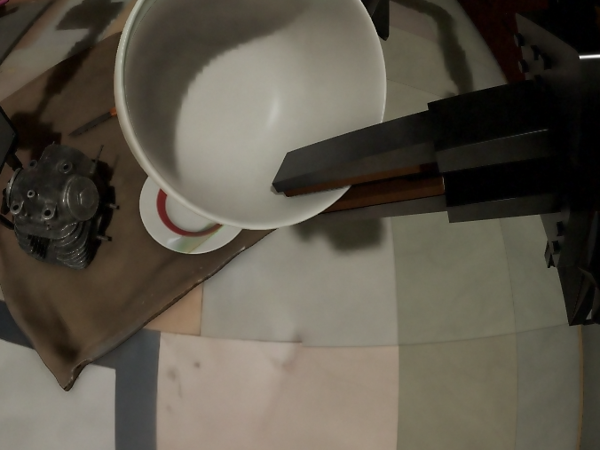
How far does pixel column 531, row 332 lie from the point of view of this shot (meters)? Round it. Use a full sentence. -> Along the camera's viewing axis, pixel column 531, row 332 is 0.54 meters out.
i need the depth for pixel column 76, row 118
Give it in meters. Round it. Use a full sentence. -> Looking through the camera, pixel column 76, row 118 is about 0.47 meters away.
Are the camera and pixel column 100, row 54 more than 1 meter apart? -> No
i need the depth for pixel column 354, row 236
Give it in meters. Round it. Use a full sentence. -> Looking through the camera, pixel column 354, row 236 is about 0.52 meters away.
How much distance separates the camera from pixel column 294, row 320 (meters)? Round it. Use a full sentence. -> Pixel column 294, row 320 appears at a camera distance of 0.44 meters.
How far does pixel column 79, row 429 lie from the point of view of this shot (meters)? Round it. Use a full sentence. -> By my estimate, pixel column 79, row 429 is 0.30 meters from the camera.
